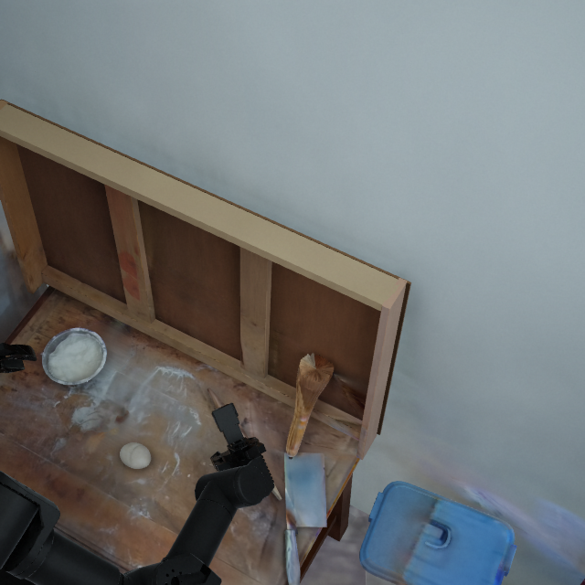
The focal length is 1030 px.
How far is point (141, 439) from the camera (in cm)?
235.6
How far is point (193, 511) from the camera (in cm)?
187.1
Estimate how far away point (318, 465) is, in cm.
231.3
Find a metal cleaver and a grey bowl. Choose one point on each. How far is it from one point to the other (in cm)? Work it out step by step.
Metal cleaver: pixel (299, 479), depth ~ 229.6 cm
Grey bowl: pixel (49, 349), depth ~ 243.4 cm
Difference in the image plane ~ 65.3 cm
Depth difference = 243.4 - 229.6 = 13.8 cm
Total distance = sqrt(difference in the image plane**2 + depth difference**2) = sqrt(65.3**2 + 13.8**2) = 66.7 cm
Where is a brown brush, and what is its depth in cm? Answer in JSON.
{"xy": [314, 380], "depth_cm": 211.2}
